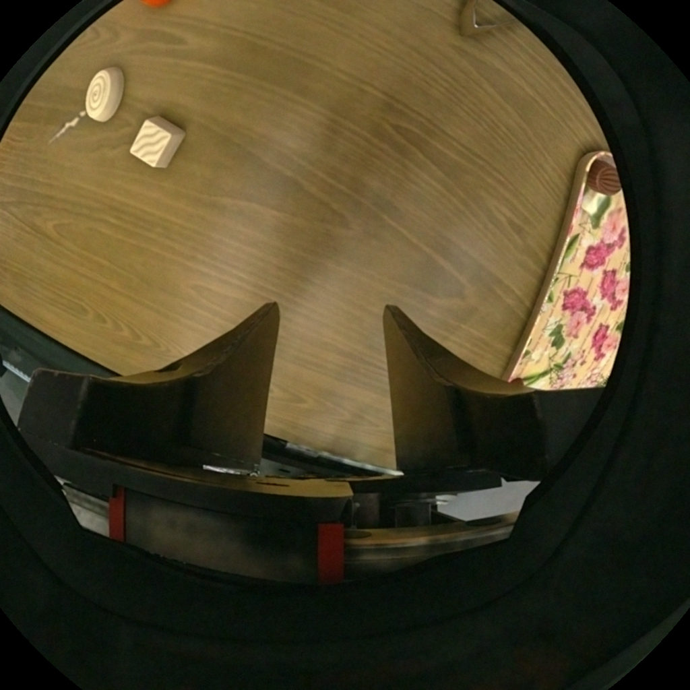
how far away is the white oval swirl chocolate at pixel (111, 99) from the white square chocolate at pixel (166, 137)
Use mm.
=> About 62 millimetres.
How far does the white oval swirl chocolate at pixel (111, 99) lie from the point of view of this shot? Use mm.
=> 103 millimetres.
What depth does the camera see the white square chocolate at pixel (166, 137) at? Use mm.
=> It's 125 millimetres away.
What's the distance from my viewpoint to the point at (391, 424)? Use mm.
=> The point at (391, 424) sits about 326 millimetres away.
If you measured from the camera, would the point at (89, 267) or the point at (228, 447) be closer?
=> The point at (228, 447) is in front.
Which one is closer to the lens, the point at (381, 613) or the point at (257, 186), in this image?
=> The point at (381, 613), by the look of it.
